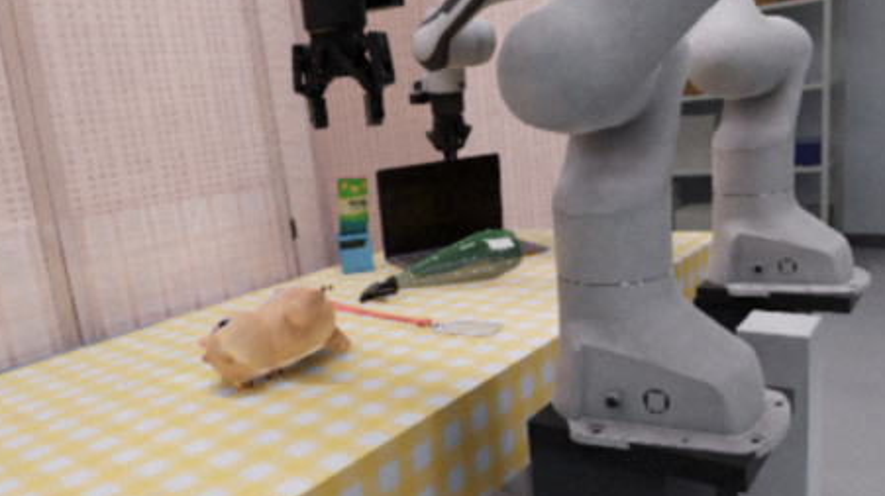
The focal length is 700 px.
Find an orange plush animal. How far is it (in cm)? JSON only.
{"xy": [279, 334], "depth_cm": 93.1}
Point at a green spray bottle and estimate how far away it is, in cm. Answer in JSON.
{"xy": [438, 271], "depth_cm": 129.0}
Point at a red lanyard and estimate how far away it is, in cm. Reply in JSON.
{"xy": [460, 328], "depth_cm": 106.3}
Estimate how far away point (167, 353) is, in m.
1.112
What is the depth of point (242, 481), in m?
0.680
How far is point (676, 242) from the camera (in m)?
1.468
